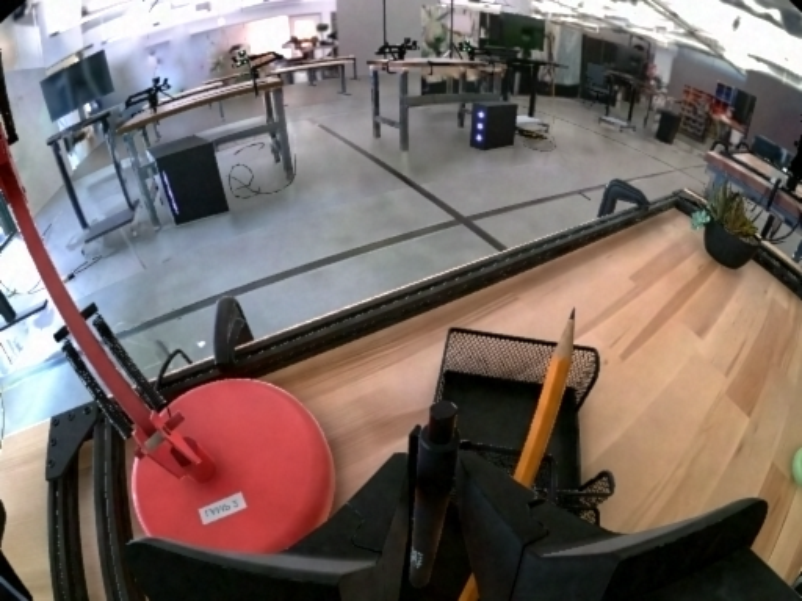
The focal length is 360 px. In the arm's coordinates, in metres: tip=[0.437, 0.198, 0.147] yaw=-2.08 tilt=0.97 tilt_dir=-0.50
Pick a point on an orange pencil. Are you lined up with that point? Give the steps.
Orange pencil: pixel (531, 443)
Spot straight below the gripper: (417, 534)
Error right in the image ~ 0.037 m
Error up in the image ~ 0.008 m
Image right, in the arm's axes = (cos(yaw), sin(yaw)) = (cos(-2.08), sin(-2.08)) = (-0.487, -0.873)
Image up, in the arm's axes = (-sin(yaw), cos(yaw)) = (0.873, -0.487)
Move = error right * image right + error up * image up = 0.037 * (-0.487, -0.873) + 0.008 * (0.873, -0.487) = (-0.011, -0.036) m
New position = tip + move = (0.437, 0.198) + (-0.011, -0.036) = (0.426, 0.162) m
Length of the move = sqrt((-0.011)**2 + (-0.036)**2) = 0.038 m
Lined up (within 0.02 m)? 0.038 >= 0.02, so no
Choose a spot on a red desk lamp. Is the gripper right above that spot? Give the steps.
Red desk lamp: pixel (237, 460)
Spot straight below the gripper: (417, 534)
Error right in the image ~ -0.105 m
Error up in the image ~ 0.031 m
Image right, in the arm's axes = (cos(yaw), sin(yaw)) = (cos(-2.08), sin(-2.08)) = (-0.487, -0.873)
Image up, in the arm's axes = (-sin(yaw), cos(yaw)) = (0.873, -0.487)
Move = error right * image right + error up * image up = -0.105 * (-0.487, -0.873) + 0.031 * (0.873, -0.487) = (0.078, 0.077) m
New position = tip + move = (0.437, 0.198) + (0.078, 0.077) = (0.515, 0.275) m
Length of the move = sqrt(0.078**2 + 0.077**2) = 0.110 m
Lined up (within 0.02 m)? 0.110 >= 0.02, so no
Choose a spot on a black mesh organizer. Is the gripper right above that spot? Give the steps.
Black mesh organizer: pixel (500, 406)
Spot straight below the gripper: (417, 534)
Error right in the image ~ 0.061 m
Error up in the image ~ 0.088 m
Image right, in the arm's axes = (cos(yaw), sin(yaw)) = (cos(-2.08), sin(-2.08)) = (-0.487, -0.873)
Image up, in the arm's axes = (-sin(yaw), cos(yaw)) = (0.873, -0.487)
Move = error right * image right + error up * image up = 0.061 * (-0.487, -0.873) + 0.088 * (0.873, -0.487) = (0.047, -0.096) m
New position = tip + move = (0.437, 0.198) + (0.047, -0.096) = (0.484, 0.102) m
Length of the move = sqrt(0.047**2 + (-0.096)**2) = 0.107 m
Lined up (within 0.02 m)? 0.107 >= 0.02, so no
